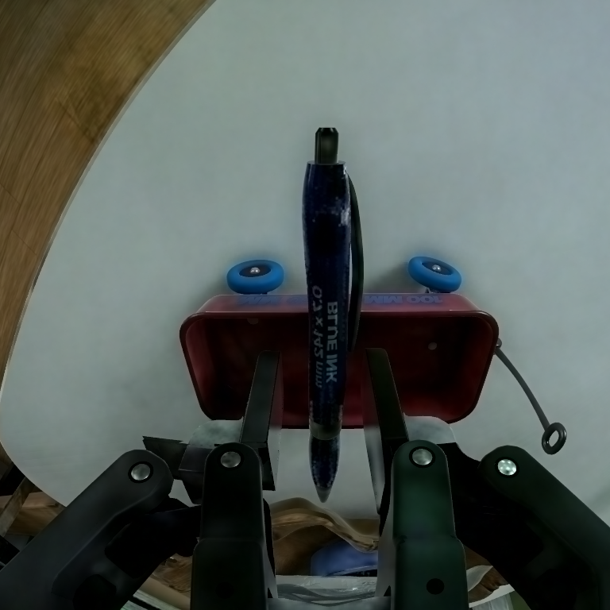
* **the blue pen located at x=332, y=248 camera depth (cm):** 8.0
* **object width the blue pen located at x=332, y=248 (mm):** 14
